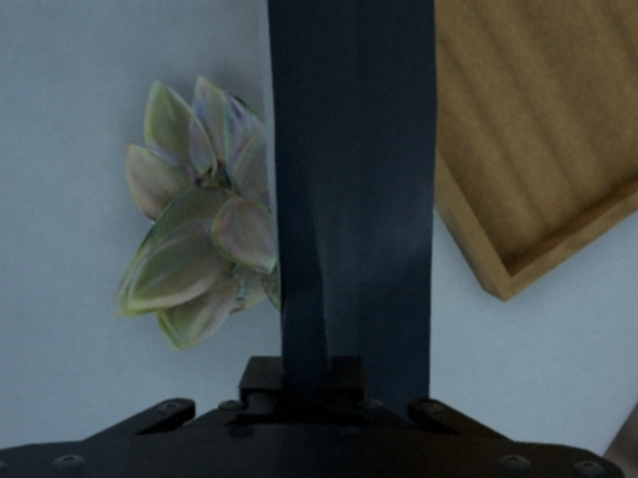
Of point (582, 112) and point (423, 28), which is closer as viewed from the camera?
point (423, 28)

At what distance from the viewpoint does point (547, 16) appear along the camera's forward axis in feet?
1.497

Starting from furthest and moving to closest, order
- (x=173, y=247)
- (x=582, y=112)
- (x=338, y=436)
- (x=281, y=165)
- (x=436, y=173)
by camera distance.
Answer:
(x=582, y=112) → (x=436, y=173) → (x=173, y=247) → (x=281, y=165) → (x=338, y=436)

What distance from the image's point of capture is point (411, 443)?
145 mm

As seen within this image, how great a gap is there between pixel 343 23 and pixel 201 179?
0.162 meters

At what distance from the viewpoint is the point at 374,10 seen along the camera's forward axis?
10.25 inches

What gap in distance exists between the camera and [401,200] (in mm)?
286

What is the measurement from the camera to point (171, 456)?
14.1 cm

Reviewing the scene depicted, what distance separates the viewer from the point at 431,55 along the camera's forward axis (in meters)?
0.303

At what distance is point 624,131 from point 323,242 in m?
0.298

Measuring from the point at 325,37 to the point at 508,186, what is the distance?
25.8cm

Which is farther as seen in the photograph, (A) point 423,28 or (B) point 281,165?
(A) point 423,28

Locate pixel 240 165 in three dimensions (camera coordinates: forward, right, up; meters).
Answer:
(0.378, -0.029, 0.027)

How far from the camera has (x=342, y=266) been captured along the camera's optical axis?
24.3 centimetres

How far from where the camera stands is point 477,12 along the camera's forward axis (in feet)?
1.473

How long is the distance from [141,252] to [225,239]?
0.103ft

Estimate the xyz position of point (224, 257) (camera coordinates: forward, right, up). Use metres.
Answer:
(0.376, -0.035, -0.007)
